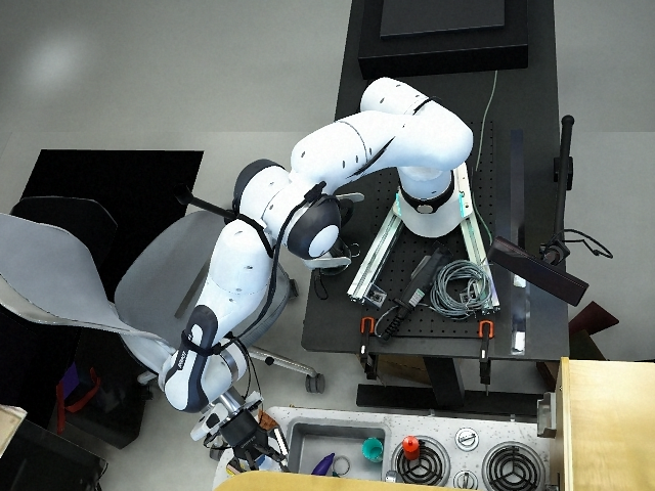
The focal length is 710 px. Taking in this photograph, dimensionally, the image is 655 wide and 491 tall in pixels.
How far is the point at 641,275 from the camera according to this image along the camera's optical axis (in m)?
2.264

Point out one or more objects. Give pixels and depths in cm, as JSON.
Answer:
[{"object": "turquoise cup", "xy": [374, 453], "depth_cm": 169.8}, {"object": "red sauce bottle", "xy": [409, 444], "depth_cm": 150.7}]

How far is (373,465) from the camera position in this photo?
1.686m

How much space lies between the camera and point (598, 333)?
220.7 cm

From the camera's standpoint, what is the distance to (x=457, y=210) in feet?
5.264

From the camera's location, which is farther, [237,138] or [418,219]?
[237,138]

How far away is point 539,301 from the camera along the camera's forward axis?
61.54 inches

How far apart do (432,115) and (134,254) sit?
5.764 ft

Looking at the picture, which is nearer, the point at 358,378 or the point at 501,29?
the point at 501,29

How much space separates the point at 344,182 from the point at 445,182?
13.62 inches

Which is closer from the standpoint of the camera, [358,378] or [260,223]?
[260,223]

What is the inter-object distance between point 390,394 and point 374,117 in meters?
1.187

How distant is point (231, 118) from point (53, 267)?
1391mm

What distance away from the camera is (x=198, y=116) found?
3042mm

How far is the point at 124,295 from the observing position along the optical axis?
7.017 feet

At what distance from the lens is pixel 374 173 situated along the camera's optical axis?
6.022ft

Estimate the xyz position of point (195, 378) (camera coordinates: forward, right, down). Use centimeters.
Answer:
(131.9, -24.6, 24.9)

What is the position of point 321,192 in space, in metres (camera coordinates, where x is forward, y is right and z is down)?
(1.209, -0.010, -0.090)
